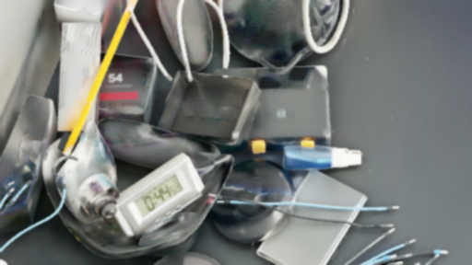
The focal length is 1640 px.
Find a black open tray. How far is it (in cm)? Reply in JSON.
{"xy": [217, 111], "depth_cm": 196.6}
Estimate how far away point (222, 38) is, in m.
2.06
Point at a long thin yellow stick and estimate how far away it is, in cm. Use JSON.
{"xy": [82, 119], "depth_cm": 191.8}
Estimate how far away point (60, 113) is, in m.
1.95
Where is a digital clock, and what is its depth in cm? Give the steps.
Position in the image: (152, 203)
Edge pixels: (118, 223), (196, 171)
Size in the image = sqrt((196 - 118)^2 + (223 - 171)^2) = 94 px
Physical size ≈ 10.8 cm
Depth = focal length * physical size / size in the image = 1640 * 10.8 / 94 = 188.4 cm
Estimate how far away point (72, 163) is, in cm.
188.7
